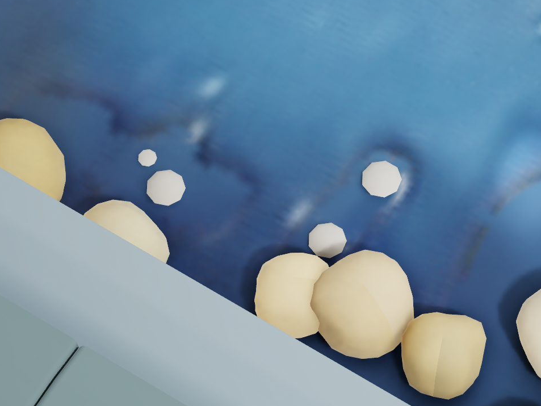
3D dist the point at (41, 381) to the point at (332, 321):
19.9 in
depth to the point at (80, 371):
13.2 in
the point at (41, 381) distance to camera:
13.2 in
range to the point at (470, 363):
33.0 in
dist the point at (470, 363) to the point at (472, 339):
0.3 in
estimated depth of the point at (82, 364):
13.3 in
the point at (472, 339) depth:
33.1 in
